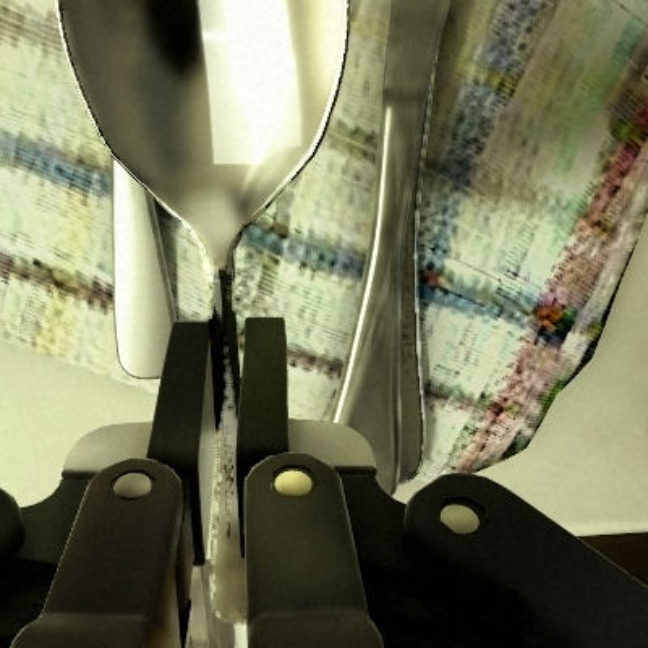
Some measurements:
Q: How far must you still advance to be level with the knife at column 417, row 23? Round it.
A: 6 cm
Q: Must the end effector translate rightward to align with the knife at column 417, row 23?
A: Yes
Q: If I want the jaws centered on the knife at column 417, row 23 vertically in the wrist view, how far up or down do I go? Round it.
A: Up by 5 cm
